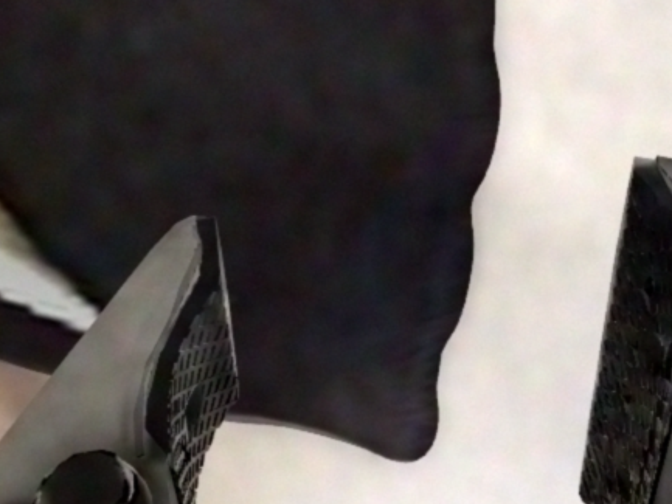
How far apart are pixel (233,180) and pixel (317,0) in real space, point to point? -> approximately 0.052 m
Between pixel (303,286) and pixel (190,126), how far is it? -> approximately 0.053 m
Estimate the true distance between pixel (165,318) and pixel (298,186). -> approximately 0.136 m
I want to know how far pixel (233,180) is from the camera. -> approximately 0.243 m
Can you see whether pixel (165,318) or pixel (317,0) is farther from the camera? -> pixel (317,0)
Does pixel (303,286) lie beyond 0.11 m of the camera? Write 1 for yes and 0 for no. -> 1
